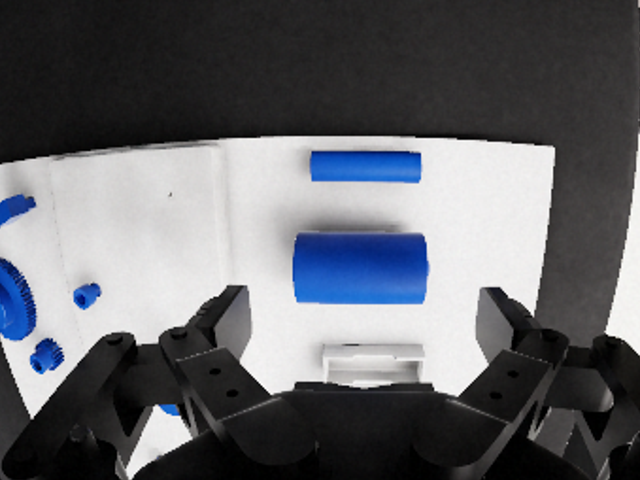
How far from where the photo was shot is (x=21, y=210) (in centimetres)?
19.8

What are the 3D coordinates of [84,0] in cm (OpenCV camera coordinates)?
(-14.3, -14.2, 18.3)

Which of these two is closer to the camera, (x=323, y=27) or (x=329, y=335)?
(x=323, y=27)

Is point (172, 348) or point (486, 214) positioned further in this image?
point (486, 214)

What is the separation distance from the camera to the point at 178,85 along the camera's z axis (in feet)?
0.63

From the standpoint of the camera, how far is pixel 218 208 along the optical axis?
0.19m

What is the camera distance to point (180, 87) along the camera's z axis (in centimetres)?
19.3

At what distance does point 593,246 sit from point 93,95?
0.982ft

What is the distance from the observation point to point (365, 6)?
0.17 m

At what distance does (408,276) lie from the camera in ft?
0.54

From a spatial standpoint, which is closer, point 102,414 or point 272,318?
point 102,414

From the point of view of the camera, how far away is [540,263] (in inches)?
7.53

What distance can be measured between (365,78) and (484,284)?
12.1cm

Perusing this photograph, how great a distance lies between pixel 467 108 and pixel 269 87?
98 millimetres

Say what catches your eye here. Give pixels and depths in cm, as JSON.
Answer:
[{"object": "thin blue rod", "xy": [363, 161], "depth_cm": 17.4}, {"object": "large blue cylinder", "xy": [397, 282], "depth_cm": 16.7}, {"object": "small blue gear", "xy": [40, 361], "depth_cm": 22.2}]

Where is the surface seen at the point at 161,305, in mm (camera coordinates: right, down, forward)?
(-86, 35, 205)

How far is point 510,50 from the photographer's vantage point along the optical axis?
0.17 metres

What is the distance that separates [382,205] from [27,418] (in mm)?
366
